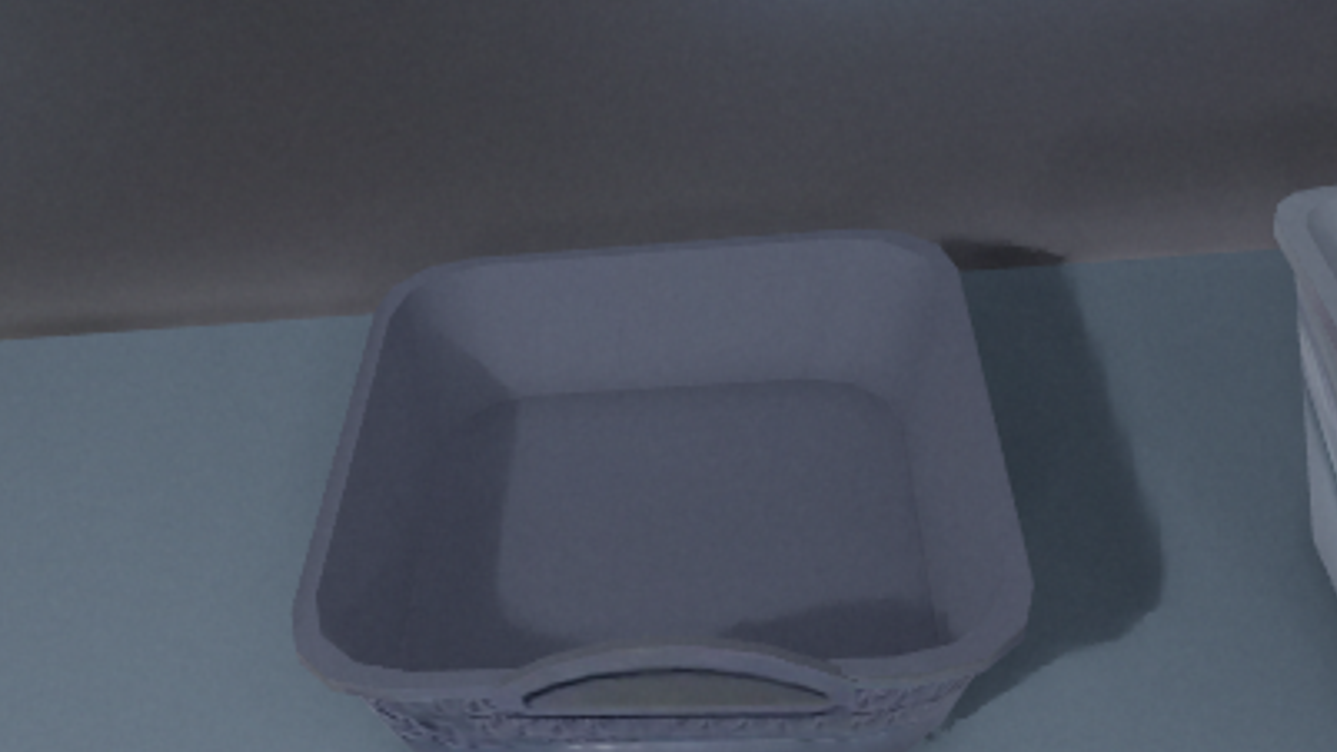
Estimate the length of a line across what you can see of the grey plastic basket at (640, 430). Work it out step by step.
Physical size ≈ 24.9 cm
Opposite edges: (320, 508), (1010, 495)
Apparent size = sqrt((1010 - 320)^2 + (508 - 495)^2) = 690 px
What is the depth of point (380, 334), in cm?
68.7
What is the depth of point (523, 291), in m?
0.722
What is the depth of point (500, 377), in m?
0.740
